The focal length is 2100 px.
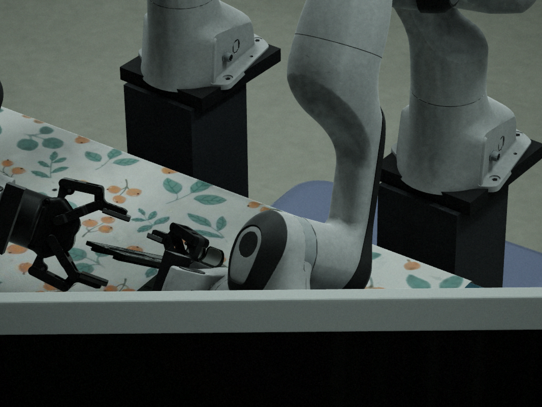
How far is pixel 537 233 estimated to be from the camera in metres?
4.306

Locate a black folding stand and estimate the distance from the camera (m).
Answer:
(102, 248), 2.722 m

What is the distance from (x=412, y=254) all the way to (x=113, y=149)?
48.4 cm

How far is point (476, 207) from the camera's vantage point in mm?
3049

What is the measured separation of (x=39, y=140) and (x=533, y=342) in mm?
1759

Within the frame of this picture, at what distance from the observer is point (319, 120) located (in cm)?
255.8

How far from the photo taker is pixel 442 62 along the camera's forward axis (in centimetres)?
295.5

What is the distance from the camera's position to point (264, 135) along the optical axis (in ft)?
15.236

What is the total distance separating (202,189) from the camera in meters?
3.105

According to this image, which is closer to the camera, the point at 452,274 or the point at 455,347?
the point at 455,347

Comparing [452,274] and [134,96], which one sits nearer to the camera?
[452,274]

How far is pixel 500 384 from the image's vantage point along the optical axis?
5.222ft

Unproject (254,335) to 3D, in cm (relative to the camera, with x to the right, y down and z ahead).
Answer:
(-1.2, 9.8, 156.6)

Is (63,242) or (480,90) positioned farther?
(480,90)

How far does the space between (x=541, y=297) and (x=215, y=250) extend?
4.654ft

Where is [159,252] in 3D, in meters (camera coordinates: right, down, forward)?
(-0.158, 0.069, 2.968)

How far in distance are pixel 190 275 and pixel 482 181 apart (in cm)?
64.9

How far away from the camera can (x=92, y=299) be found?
5.082 ft
